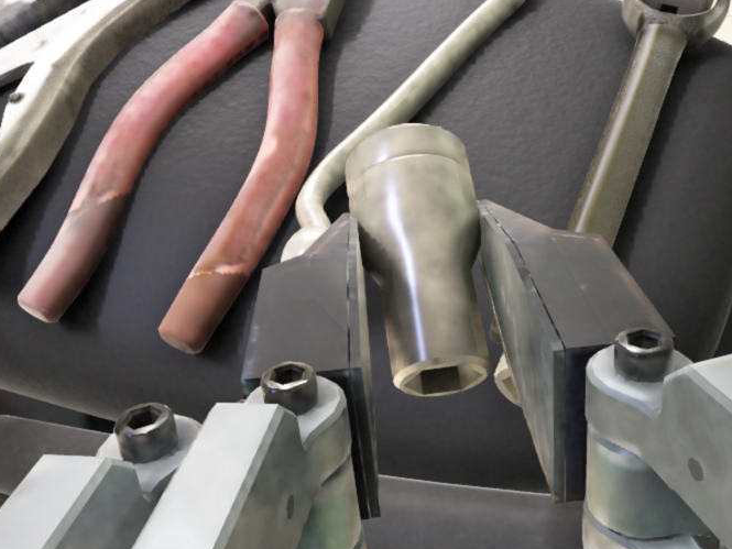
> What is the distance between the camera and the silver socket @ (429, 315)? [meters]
Approximately 0.116 meters
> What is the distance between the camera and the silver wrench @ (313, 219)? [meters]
Approximately 0.201 meters
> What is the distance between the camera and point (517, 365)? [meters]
Approximately 0.105 meters
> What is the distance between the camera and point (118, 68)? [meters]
Approximately 0.268 meters
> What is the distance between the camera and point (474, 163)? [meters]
Approximately 0.229 meters
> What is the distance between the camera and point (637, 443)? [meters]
Approximately 0.071 meters
